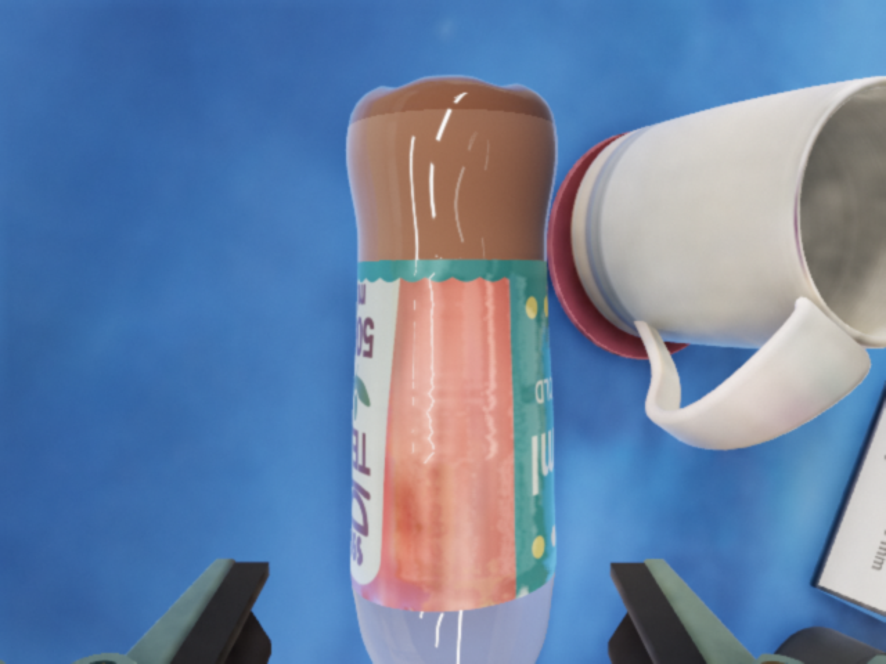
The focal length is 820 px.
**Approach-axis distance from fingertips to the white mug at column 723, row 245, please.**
In the pointing direction, the distance still to close between the jaws and the white mug at column 723, row 245 is 4.5 centimeters.

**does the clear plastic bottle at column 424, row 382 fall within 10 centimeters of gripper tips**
yes

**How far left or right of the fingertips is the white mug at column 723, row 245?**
To line the gripper up with the white mug at column 723, row 245, it needs to move 8.0 centimeters to the right.

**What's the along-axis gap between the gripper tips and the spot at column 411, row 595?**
Along the gripper's pointing direction, the spot at column 411, row 595 lies ahead of the fingertips by 3.5 centimeters.

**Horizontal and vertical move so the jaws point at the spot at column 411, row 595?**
The end effector points straight at the spot at column 411, row 595 after shifting 0.8 centimeters to the left and 1.9 centimeters down.

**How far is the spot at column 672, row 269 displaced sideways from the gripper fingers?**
The side offset from the fingertips to the spot at column 672, row 269 works out to 7.1 centimeters to the right.

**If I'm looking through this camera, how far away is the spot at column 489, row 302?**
The camera's distance to the spot at column 489, row 302 comes out to 22.9 centimeters.

